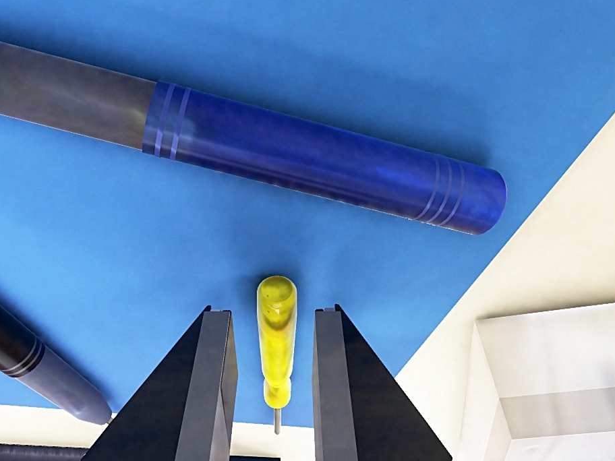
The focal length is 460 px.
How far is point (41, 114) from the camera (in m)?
0.070
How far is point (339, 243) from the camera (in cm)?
10.8
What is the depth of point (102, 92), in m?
0.070
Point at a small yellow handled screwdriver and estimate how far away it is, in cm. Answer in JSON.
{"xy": [269, 298], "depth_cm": 11.1}
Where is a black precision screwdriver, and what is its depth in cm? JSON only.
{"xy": [21, 361], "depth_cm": 12.9}
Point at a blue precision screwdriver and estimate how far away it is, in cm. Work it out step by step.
Position in the image: (456, 187)
Edges: (211, 170), (229, 99)
Apparent size = sqrt((229 - 211)**2 + (170 - 99)**2) = 73 px
Actual size ~ 1.2 cm
Distance = focal length * actual size / apparent size = 460 * 1.2 / 73 = 7.6 cm
